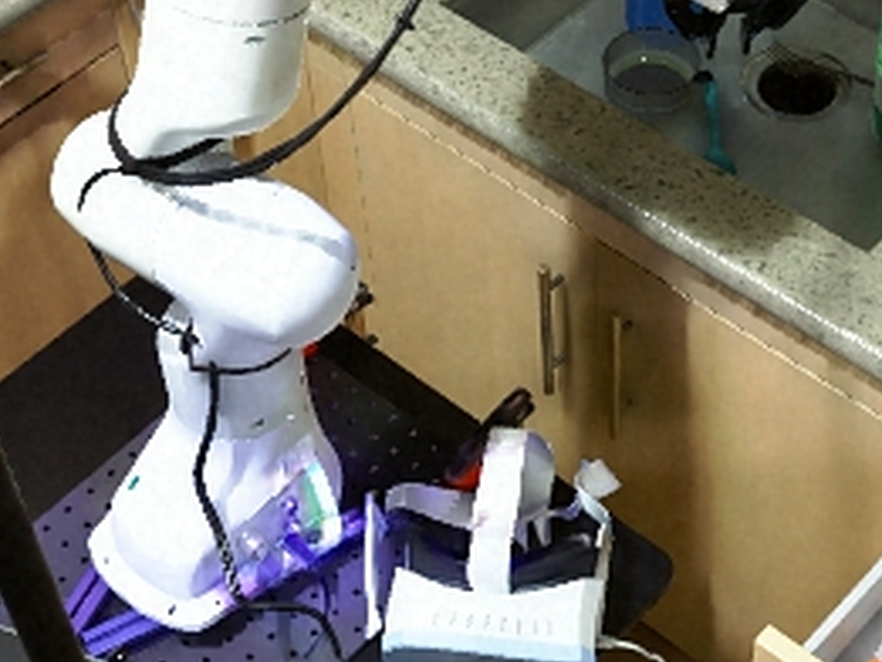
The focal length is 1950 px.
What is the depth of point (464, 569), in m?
1.561
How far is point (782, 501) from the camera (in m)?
1.969
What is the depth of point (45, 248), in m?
2.268
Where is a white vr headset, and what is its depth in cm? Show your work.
Pixel: (545, 629)
Edge pixels: (405, 549), (607, 571)
Apparent size = √((607 - 405)² + (571 - 549)²) = 203 px
Actual size ≈ 16.8 cm
Depth = focal length × actual size / apparent size = 1950 × 16.8 / 203 = 161.4 cm
